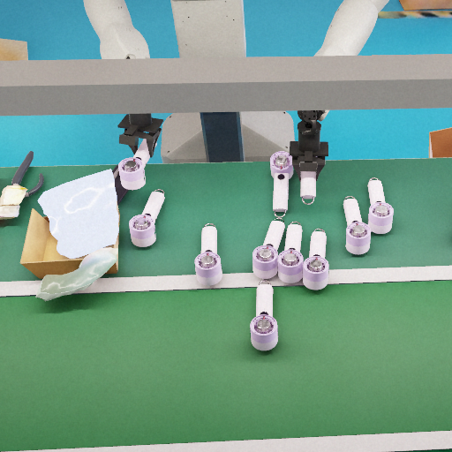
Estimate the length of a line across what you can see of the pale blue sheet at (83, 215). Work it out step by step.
Actual size ~ 18.4 cm
Opposite edges: (49, 227), (116, 205)
Size in pixels = sqrt((116 - 49)**2 + (227 - 205)**2) = 71 px
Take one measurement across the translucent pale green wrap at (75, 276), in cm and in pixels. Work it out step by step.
Actual size ~ 21.2 cm
Opposite edges: (35, 297), (116, 257)
Size in pixels = sqrt((116 - 35)**2 + (297 - 257)**2) = 90 px
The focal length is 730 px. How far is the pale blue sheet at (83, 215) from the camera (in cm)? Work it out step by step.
Depth = focal length * actual size / size in pixels = 730 * 18.4 / 71 = 189.2 cm
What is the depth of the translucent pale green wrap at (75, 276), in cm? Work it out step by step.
Depth = focal length * actual size / size in pixels = 730 * 21.2 / 90 = 172.0 cm
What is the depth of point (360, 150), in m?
3.151
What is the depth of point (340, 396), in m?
1.672
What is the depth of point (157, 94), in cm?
75.5
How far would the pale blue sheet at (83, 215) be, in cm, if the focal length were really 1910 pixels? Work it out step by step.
Depth = focal length * actual size / size in pixels = 1910 * 18.4 / 71 = 495.0 cm
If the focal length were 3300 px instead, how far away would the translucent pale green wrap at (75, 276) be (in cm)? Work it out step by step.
Depth = focal length * actual size / size in pixels = 3300 * 21.2 / 90 = 777.3 cm
